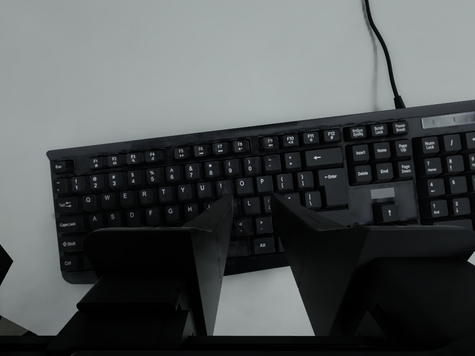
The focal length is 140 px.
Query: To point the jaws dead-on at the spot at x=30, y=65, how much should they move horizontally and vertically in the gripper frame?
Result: Move 27.2 cm to the left and 12.3 cm up.
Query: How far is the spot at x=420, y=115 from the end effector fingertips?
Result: That's about 17.8 cm.
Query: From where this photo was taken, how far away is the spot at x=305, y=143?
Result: 13.5 cm or so.
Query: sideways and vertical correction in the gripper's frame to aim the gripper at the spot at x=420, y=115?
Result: The alignment correction needed for the spot at x=420, y=115 in the end effector's frame is 16.0 cm to the right and 6.2 cm up.
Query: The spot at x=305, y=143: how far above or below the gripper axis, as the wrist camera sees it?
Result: Offset is 3.7 cm up.
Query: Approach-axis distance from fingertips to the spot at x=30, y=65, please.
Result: Around 12.1 cm to go.
